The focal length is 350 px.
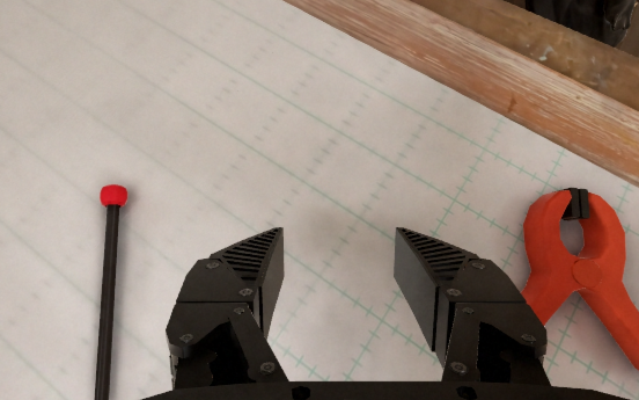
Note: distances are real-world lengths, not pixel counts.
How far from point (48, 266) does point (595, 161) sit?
0.406 meters

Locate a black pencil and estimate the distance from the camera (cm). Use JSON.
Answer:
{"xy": [111, 244], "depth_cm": 23.7}

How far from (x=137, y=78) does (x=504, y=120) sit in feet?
0.987

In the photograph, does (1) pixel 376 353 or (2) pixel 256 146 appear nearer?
(1) pixel 376 353

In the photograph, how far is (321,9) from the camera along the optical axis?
32.1cm

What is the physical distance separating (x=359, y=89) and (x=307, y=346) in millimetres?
196

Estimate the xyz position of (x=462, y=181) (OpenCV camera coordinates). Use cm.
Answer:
(10.5, -1.4, 25.6)

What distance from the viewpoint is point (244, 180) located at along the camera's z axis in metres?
0.262

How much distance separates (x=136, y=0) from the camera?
1.052 ft

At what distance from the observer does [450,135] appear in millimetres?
269

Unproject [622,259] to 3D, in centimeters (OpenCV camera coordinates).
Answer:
(18.8, 3.6, 21.8)

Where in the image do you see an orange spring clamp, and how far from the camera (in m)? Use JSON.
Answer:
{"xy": [595, 278], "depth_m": 0.214}

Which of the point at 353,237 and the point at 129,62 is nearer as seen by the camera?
the point at 353,237

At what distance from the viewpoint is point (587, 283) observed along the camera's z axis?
213 millimetres

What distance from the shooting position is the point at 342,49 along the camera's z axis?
0.298m

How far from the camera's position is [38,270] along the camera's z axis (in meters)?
0.244

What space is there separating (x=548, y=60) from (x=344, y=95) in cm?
19.0

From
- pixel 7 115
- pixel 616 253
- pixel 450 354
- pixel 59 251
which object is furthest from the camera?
pixel 7 115

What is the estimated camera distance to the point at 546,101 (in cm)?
28.5
